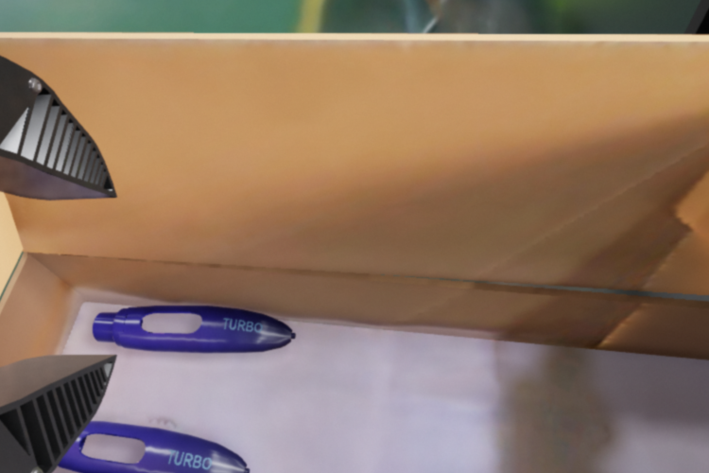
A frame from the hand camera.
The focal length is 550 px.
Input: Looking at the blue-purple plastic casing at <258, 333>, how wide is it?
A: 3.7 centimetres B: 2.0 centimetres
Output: A
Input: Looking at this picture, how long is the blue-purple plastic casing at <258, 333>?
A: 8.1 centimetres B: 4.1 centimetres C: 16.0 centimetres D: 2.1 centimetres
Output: C
